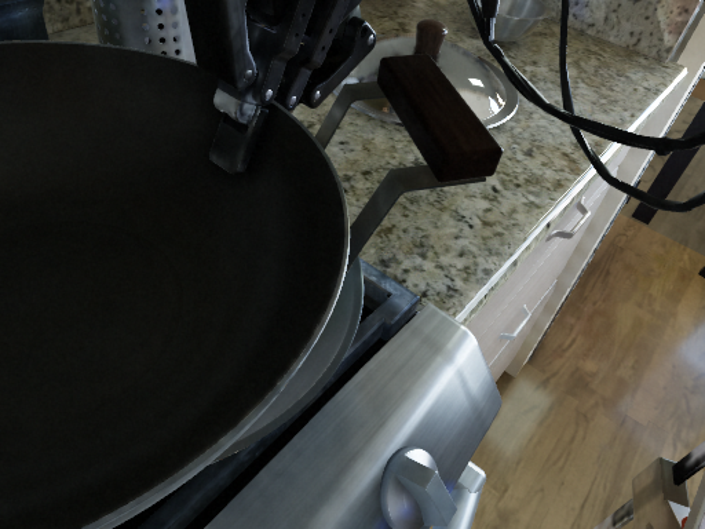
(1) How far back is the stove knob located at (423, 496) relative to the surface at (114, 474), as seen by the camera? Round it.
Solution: 13 cm
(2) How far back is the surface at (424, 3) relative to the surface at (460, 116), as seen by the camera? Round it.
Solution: 74 cm
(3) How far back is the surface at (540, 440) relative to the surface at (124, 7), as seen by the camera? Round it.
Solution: 86 cm
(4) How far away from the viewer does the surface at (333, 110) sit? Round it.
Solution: 26 cm
